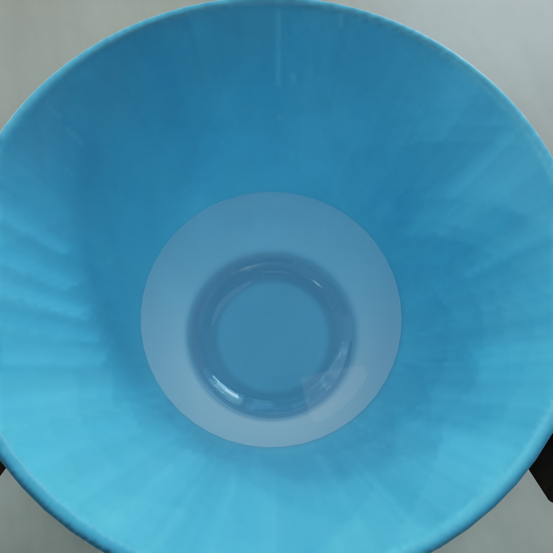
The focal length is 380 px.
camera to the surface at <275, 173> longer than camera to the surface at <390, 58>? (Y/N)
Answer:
Y.
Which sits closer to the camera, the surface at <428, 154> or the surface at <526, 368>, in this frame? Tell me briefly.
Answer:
The nearer one is the surface at <526, 368>.
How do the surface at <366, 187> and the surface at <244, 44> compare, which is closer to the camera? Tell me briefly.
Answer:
Should be the surface at <244, 44>.
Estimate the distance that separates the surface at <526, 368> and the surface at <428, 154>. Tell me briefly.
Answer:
Around 0.038 m.
